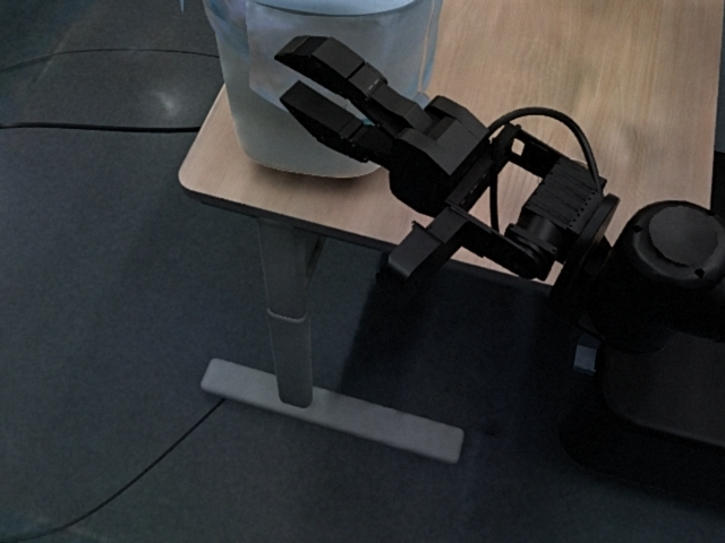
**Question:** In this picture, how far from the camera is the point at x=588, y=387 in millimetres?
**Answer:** About 1186 mm

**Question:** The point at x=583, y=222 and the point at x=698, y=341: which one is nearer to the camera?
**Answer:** The point at x=583, y=222

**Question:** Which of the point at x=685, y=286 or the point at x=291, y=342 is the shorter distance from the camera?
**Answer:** The point at x=685, y=286

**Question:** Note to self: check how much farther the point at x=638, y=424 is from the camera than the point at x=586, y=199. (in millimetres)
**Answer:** About 542 mm

